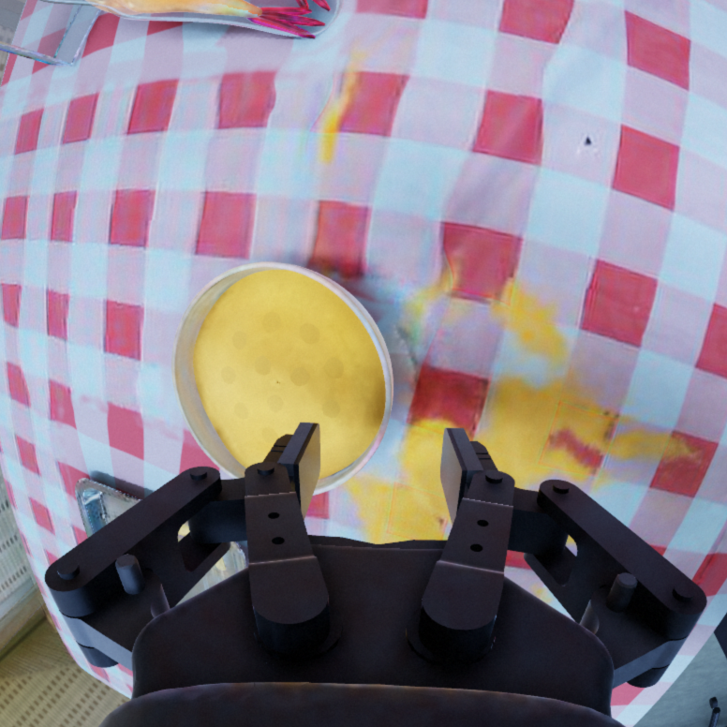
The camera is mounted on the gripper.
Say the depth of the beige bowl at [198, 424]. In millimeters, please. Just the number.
217

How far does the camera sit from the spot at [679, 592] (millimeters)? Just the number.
57

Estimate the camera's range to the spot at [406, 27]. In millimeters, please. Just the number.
189

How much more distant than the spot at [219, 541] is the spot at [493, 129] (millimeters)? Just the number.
87

